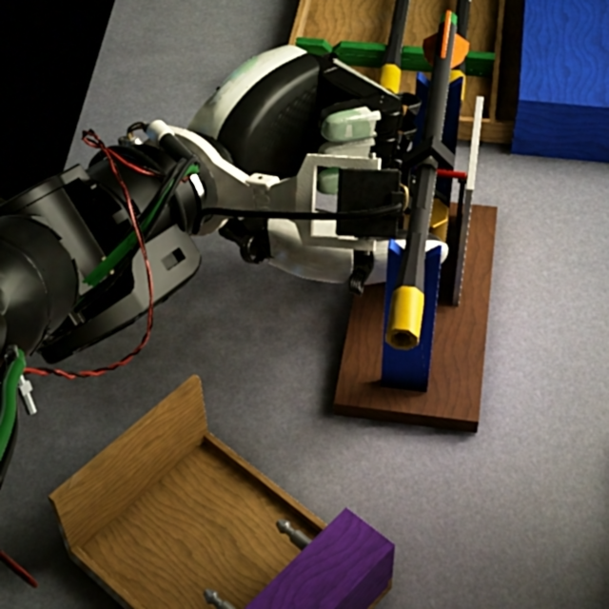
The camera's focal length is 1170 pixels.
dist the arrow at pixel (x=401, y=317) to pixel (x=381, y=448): 5.5 inches
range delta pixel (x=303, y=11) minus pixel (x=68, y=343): 15.0 inches
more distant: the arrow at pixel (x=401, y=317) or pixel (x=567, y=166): pixel (x=567, y=166)
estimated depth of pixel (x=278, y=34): 37.5 inches
